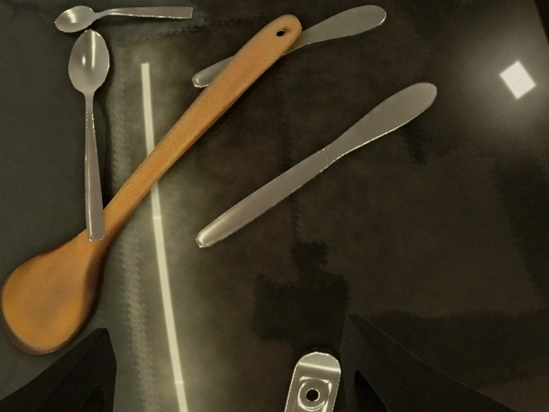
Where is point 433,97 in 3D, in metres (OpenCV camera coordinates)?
(0.107, -0.073, 0.278)

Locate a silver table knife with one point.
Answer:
(411, 97)

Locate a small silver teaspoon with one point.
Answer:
[68,24]

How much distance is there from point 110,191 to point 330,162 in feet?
0.493

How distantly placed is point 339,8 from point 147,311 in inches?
9.78

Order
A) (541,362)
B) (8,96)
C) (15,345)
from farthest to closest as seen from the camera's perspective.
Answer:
(8,96)
(15,345)
(541,362)

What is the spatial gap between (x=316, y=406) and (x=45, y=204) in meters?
0.238

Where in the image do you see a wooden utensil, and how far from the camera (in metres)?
[32, 305], 0.280 metres

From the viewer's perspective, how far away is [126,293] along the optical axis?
283 mm

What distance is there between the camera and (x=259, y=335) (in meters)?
0.273

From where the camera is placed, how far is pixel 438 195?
27.3 cm

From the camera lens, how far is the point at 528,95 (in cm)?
27.6

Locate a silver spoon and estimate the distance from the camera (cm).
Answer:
(82, 63), 29.8 cm

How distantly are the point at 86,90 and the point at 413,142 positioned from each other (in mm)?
229

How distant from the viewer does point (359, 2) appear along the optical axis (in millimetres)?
292

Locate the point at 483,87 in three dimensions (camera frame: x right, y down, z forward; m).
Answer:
(0.146, -0.085, 0.279)

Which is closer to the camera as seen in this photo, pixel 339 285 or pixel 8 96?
pixel 339 285

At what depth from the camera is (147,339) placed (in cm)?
27.8

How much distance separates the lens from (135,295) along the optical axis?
0.282 meters

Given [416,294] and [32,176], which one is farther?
[32,176]

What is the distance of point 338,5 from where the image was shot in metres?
0.293
